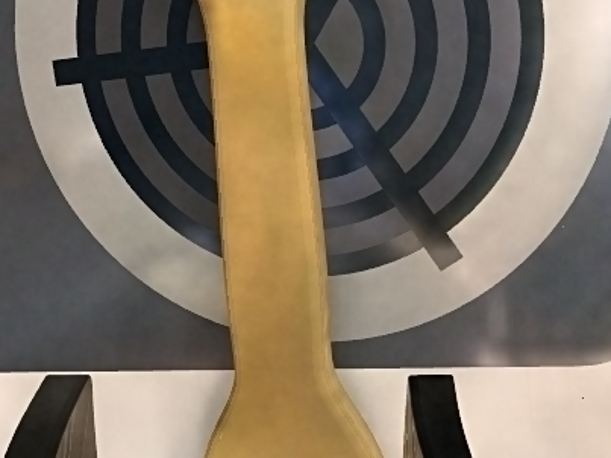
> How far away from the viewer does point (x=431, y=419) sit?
14.6 centimeters from the camera.
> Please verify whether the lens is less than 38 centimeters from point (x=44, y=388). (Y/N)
Y.
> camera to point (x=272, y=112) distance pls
Roughly 19.0 centimeters from the viewpoint.
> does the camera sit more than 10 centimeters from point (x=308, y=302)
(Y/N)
Y.
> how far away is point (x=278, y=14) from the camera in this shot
Point (x=278, y=14) sits about 18.6 centimeters away.
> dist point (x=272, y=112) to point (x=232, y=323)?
Straight line: 4.1 centimeters.
